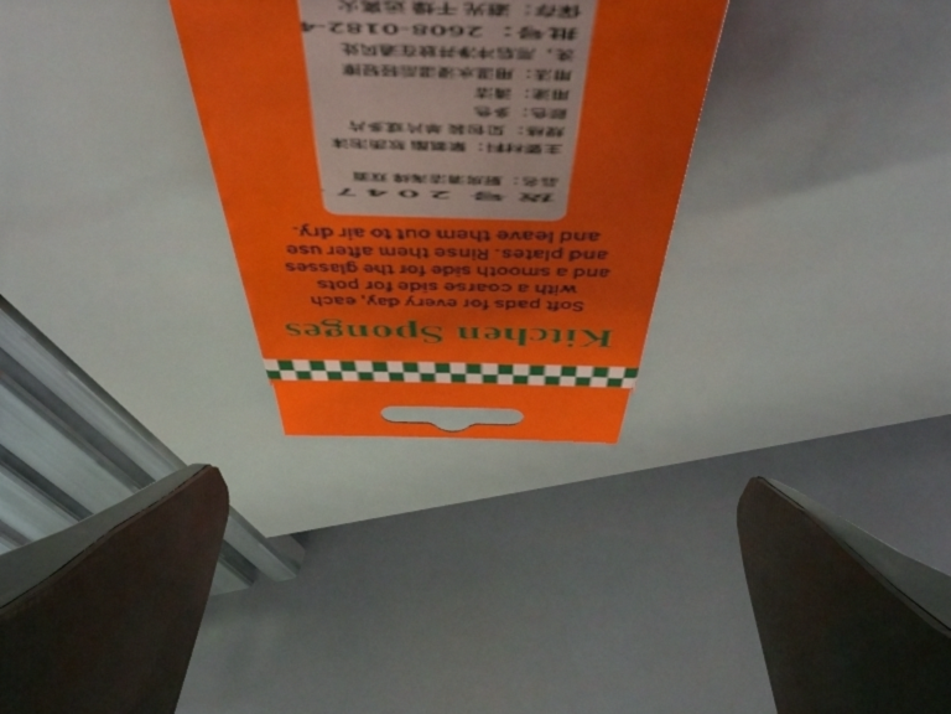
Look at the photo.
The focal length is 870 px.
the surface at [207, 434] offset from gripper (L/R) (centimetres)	left: 8.1
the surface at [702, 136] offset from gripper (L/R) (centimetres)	right: 4.3
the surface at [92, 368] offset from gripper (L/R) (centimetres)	left: 10.6
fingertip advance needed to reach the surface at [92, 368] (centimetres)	6.8
